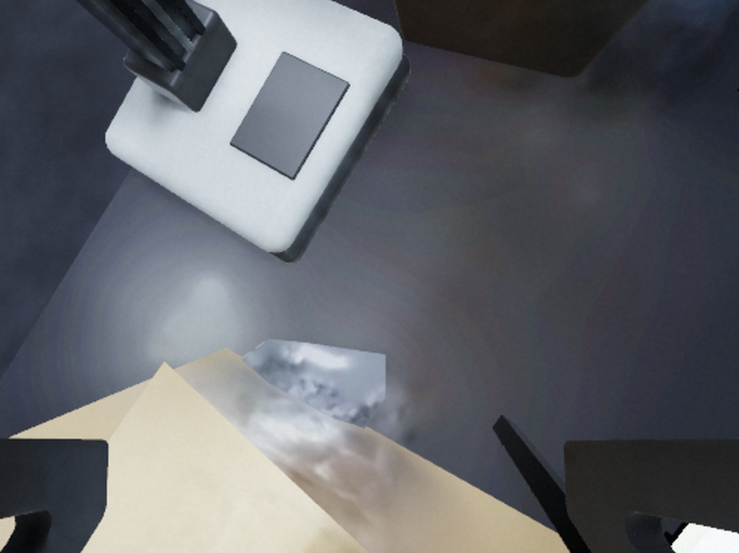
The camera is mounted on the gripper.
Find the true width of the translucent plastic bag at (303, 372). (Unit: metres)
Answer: approx. 0.125 metres
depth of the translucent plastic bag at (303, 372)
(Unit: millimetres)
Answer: approx. 769 millimetres
